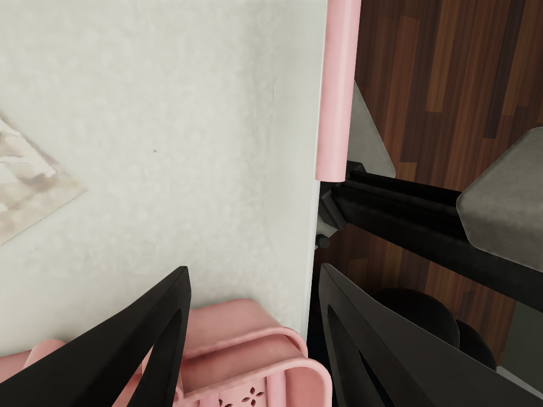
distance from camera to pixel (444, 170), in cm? 133.9
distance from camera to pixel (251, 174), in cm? 27.5
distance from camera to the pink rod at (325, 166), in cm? 16.3
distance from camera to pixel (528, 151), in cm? 36.4
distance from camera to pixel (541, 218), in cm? 29.4
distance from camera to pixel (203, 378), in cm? 19.7
